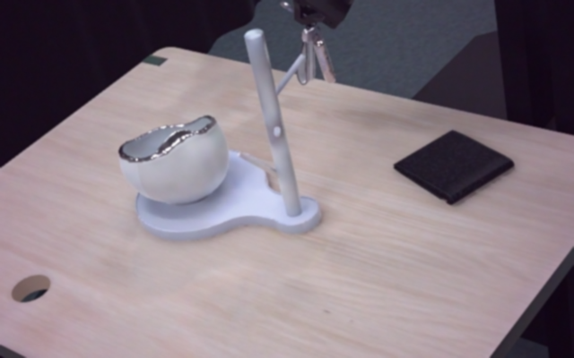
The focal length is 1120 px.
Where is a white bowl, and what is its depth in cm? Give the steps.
Position in the image: (158, 153)
Endpoints: (125, 178), (229, 152)
Size in the image = √((229 - 125)² + (178 - 152)²) = 107 px
Real size ≈ 13.0 cm
Distance = focal length × real size / size in the image = 1120 × 13.0 / 107 = 136.1 cm
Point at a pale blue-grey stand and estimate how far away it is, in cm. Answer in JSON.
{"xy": [267, 205], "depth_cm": 136.9}
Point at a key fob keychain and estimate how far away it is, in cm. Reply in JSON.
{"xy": [308, 34], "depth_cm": 141.3}
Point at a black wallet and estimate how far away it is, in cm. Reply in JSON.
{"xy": [459, 166], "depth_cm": 135.2}
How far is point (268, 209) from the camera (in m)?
1.361
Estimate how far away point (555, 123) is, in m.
1.916
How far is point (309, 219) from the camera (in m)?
1.327
